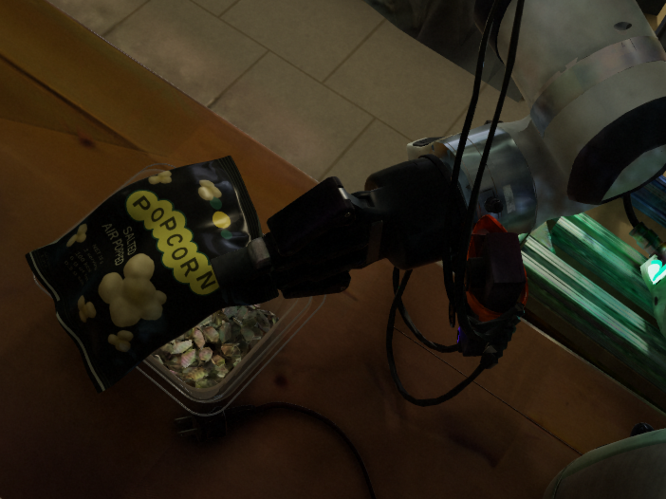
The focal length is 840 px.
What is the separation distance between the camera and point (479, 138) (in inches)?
23.76

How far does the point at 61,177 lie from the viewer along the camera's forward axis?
0.794 m

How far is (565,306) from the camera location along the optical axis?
94.3cm

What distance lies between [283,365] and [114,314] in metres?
0.190

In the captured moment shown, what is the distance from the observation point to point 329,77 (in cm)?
207.3

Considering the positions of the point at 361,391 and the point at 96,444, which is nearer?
the point at 96,444

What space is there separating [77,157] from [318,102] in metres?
1.267

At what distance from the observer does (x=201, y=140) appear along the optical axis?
834mm

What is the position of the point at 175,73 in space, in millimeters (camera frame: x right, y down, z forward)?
(-374, -418, 2012)

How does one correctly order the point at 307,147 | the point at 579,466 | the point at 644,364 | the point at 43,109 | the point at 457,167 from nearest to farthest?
the point at 457,167, the point at 579,466, the point at 43,109, the point at 644,364, the point at 307,147

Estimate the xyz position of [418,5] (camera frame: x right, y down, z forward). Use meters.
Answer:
(0.220, -0.626, 2.135)

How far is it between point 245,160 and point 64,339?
0.788 feet

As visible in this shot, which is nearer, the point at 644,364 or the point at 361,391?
the point at 361,391

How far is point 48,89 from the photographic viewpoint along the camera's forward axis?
83.9 cm

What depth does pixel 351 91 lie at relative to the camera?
2.060 m

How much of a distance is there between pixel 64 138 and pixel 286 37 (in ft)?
4.525

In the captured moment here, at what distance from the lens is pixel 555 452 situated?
2.388ft
